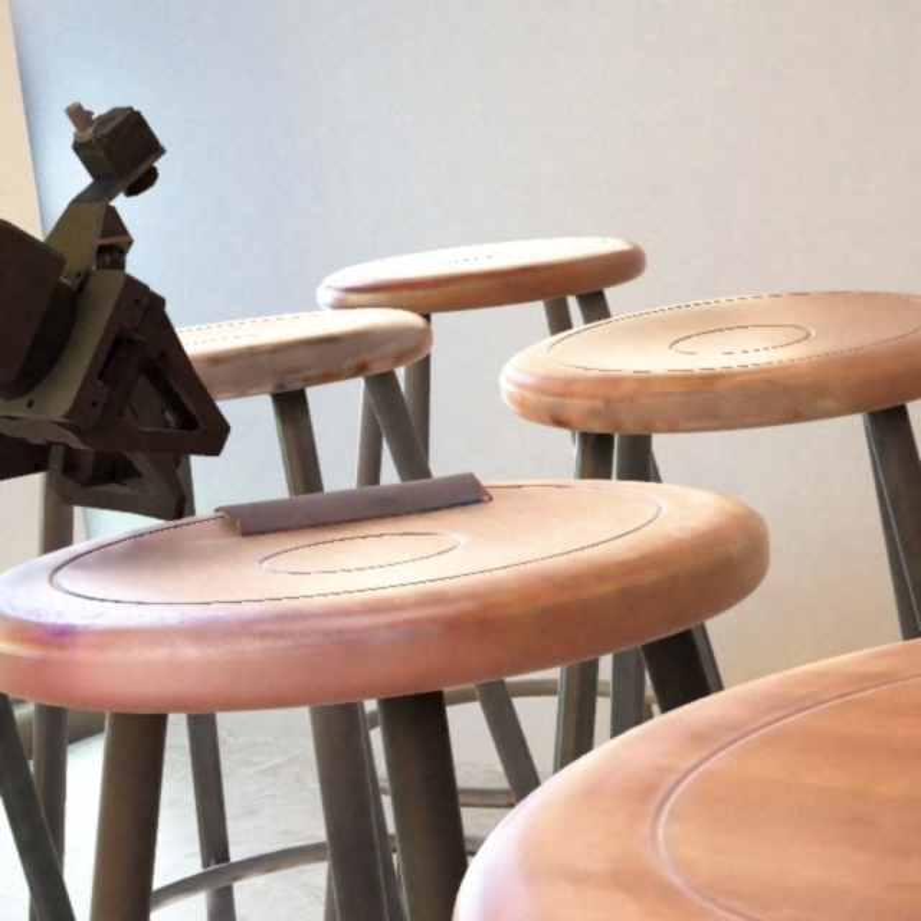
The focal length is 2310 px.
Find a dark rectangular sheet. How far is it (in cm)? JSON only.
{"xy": [252, 513], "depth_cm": 104.9}
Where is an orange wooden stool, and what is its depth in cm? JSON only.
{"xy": [377, 596], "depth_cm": 82.5}
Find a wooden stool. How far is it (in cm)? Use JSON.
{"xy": [236, 353], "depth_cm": 157.9}
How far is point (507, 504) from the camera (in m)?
1.036
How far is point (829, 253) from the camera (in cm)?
271.5
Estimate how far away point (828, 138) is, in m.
2.685
